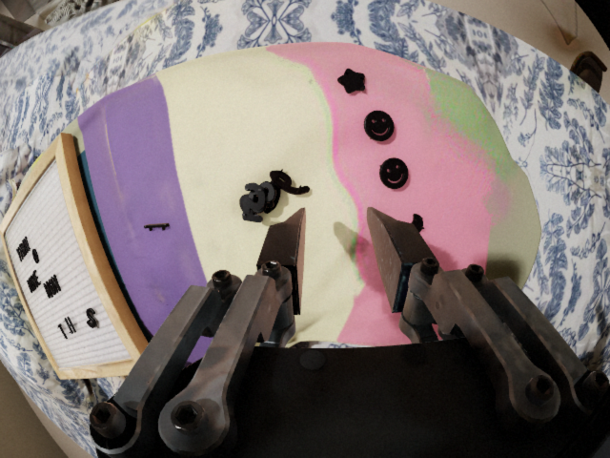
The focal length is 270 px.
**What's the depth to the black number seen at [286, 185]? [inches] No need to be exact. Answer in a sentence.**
The black number seen at [286, 185] has a depth from the camera of 6 inches.

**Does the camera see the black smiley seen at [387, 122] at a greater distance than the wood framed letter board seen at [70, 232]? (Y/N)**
N.

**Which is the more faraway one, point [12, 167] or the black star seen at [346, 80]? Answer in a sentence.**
Of the two, point [12, 167] and the black star seen at [346, 80], the farther is point [12, 167].

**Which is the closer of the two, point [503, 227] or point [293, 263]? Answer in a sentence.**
Of point [503, 227] and point [293, 263], the one in front from the camera's view is point [293, 263].

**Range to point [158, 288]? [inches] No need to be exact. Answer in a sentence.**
Measured from the camera, point [158, 288] is 7 inches away.

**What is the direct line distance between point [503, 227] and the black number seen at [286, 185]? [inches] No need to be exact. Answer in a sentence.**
Measured in 3D, the distance from point [503, 227] to the black number seen at [286, 185] is 7 inches.

